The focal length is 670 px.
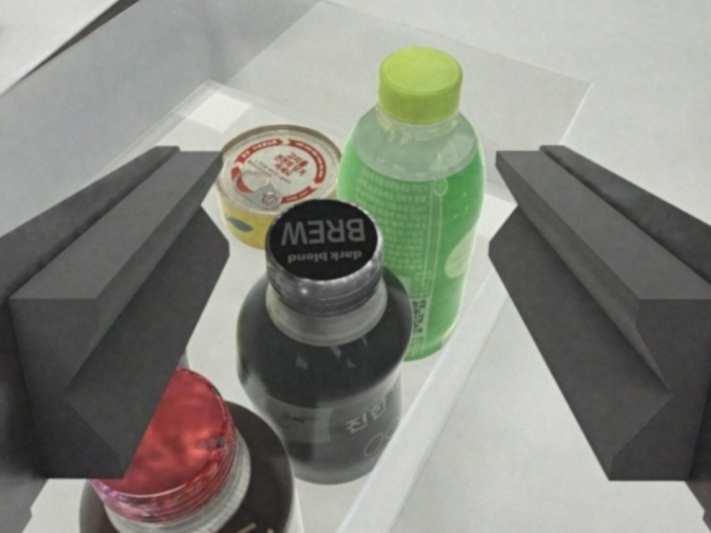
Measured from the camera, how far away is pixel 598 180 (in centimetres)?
9.2

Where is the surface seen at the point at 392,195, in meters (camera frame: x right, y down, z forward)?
(0.014, -0.027, 0.249)

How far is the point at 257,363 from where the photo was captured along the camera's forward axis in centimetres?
23.1

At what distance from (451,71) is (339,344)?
0.104 meters

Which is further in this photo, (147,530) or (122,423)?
(147,530)

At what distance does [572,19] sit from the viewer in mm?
541

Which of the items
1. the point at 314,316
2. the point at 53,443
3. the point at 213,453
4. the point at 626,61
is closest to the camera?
the point at 53,443

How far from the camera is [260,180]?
376mm

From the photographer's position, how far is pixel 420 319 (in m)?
0.305

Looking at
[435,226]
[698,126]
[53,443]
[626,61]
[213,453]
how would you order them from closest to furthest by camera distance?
[53,443] → [213,453] → [435,226] → [698,126] → [626,61]

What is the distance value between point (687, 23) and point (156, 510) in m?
0.552

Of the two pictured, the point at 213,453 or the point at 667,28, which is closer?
the point at 213,453

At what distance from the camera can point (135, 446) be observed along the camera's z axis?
0.068 meters

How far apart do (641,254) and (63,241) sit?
5.9cm

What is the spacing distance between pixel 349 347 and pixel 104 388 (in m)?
0.158

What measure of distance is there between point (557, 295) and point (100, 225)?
5.8 cm

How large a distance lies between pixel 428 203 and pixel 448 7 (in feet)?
1.188

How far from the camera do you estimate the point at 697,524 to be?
29.0cm

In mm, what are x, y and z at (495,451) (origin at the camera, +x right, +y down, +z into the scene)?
(65, 86, 310)

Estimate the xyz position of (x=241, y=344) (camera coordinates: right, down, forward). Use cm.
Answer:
(-4.1, 2.8, 23.8)

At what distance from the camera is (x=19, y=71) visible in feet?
2.208

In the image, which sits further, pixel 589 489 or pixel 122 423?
pixel 589 489

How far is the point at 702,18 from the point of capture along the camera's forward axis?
1.778ft
